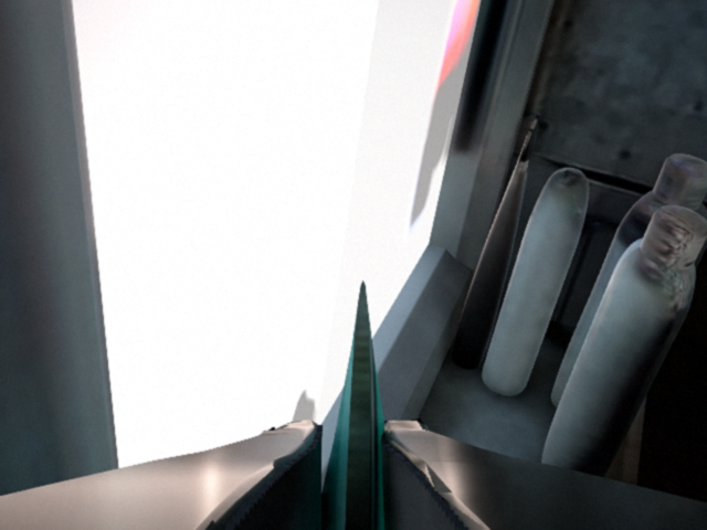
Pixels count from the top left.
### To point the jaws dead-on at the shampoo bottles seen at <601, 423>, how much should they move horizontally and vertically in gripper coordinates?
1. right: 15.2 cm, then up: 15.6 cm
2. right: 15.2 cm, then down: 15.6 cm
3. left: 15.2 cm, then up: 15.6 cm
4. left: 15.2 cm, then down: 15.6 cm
2

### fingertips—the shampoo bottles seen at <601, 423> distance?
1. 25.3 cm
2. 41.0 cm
2

